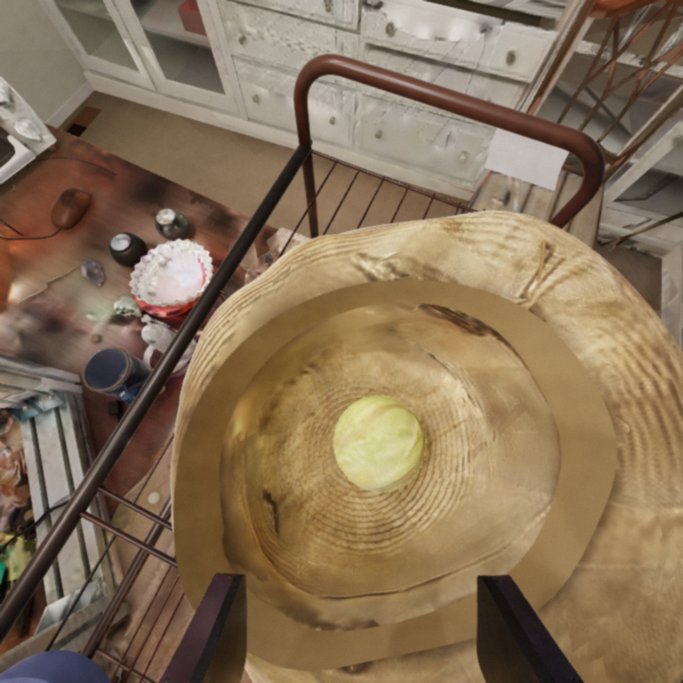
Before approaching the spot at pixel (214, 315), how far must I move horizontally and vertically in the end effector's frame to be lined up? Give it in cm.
It's 9.0 centimetres to the left and 7.5 centimetres up.
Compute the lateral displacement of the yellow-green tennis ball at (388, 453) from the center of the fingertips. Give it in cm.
Maybe 2.3 centimetres to the right.
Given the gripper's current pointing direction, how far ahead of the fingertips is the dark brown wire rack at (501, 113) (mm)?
Roughly 177 millimetres.
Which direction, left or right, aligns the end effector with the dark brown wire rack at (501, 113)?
From what I can see, right.
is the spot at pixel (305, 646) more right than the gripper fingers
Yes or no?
no
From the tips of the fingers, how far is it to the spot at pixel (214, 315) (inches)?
6.9 inches in a straight line.
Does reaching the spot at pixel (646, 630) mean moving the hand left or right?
I'd say right.
